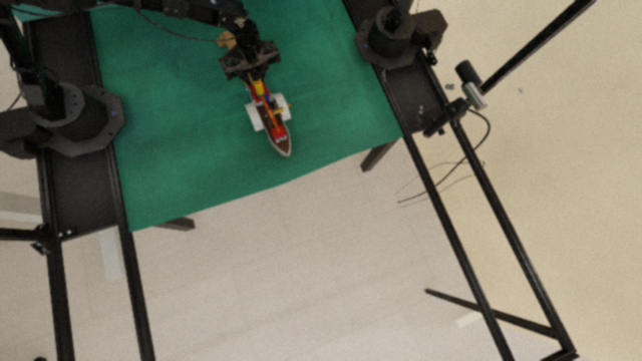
What's the depth to the spot at pixel (499, 315)? Tell me briefly.
It's roughly 86.3 cm from the lens.
Estimate how far from the lens the white boat structure @ (258, 126) is. Tell me briefly.
Looks like 70.4 cm.
Quick one: the spot at pixel (54, 242) nearer the lens than the spot at pixel (398, 28)?
yep
Along the viewing direction, how far away is the spot at pixel (193, 114)? Tell me briefly.
Somewhere near 75.1 cm.
How far is the spot at pixel (390, 128) from where the picture was taken? Tell me briefly.
78.4 cm.
Is the distance from the camera to the spot at pixel (128, 146) greater than the distance to the spot at pixel (414, 86)?
nope
